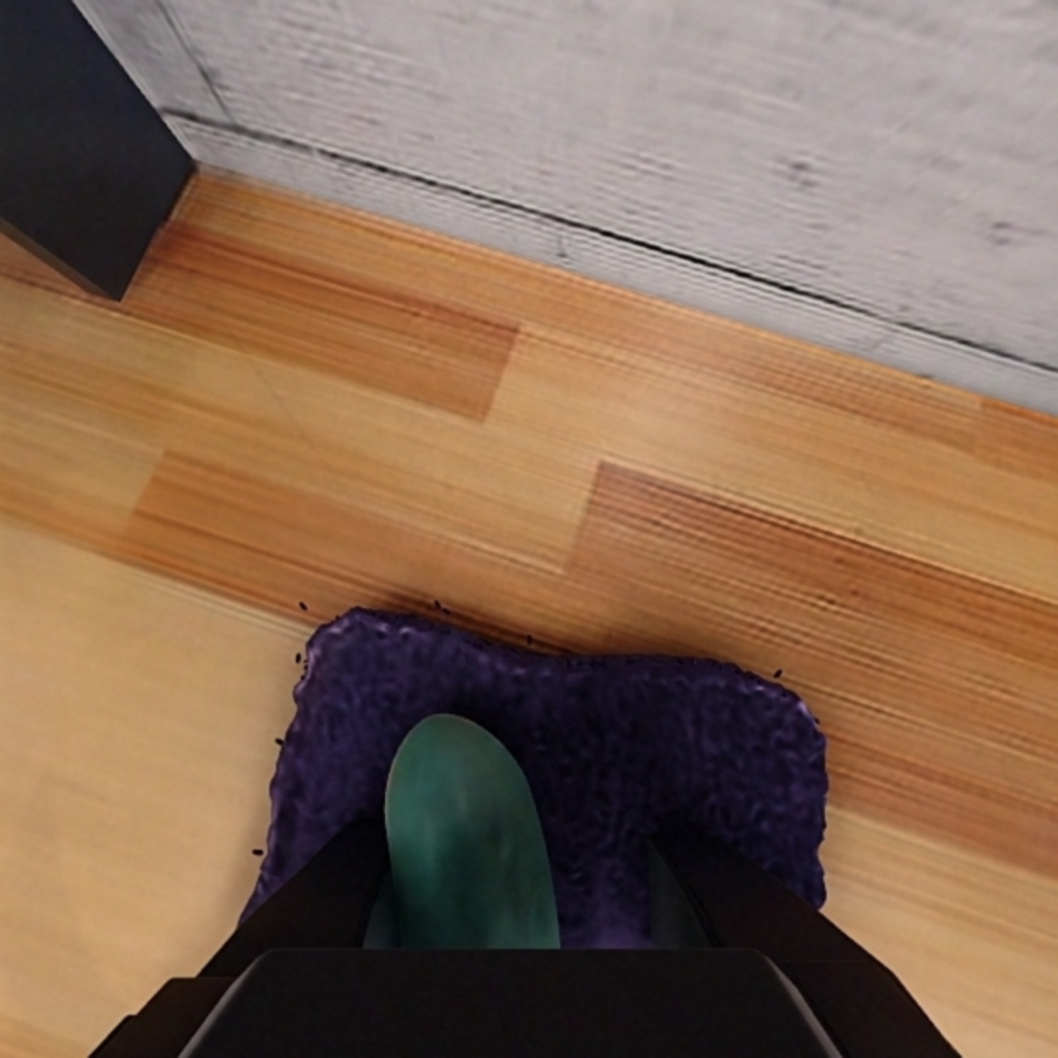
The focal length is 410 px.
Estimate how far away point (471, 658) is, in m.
0.08
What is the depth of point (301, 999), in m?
0.02
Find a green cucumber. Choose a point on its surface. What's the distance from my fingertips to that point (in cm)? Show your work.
Where the fingertips would meet: pixel (528, 871), depth ≈ 7.9 cm
Green cucumber: pixel (445, 895), depth ≈ 5.4 cm
Ahead = object depth - fingertip depth = 5.4 - 7.9 = -2.5 cm
Right of the fingertips ≈ -1.1 cm
Down from the fingertips ≈ -1.8 cm
Straight-line distance = √(ahead² + right² + down²) = √((-2.5)² + (-1.1)² + (-1.8)²) = 3.3 cm
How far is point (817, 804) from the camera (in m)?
0.08
